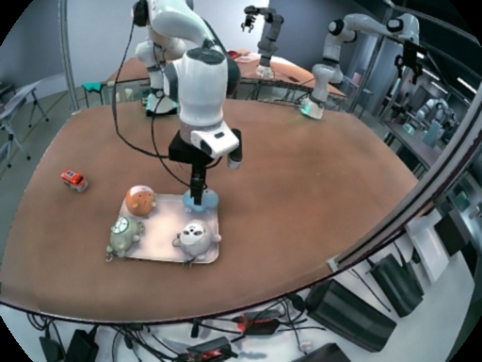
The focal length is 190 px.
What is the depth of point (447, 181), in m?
0.20
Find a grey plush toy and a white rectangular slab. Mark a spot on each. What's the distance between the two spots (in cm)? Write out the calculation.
Grey plush toy: pixel (196, 238), depth ≈ 43.1 cm
White rectangular slab: pixel (418, 232), depth ≈ 60.2 cm
Gap in the image plane ≈ 96.1 cm
Depth gap = 60.2 - 43.1 = 17.1 cm
Distance = √(gap in the image plane² + depth gap²) = √(96.1² + 17.1²) = 97.6 cm
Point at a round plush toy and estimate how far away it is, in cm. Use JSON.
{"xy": [141, 197], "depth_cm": 48.0}
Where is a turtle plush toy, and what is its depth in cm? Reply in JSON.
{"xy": [120, 238], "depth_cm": 39.3}
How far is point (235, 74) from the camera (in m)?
0.38
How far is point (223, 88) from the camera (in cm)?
30.2
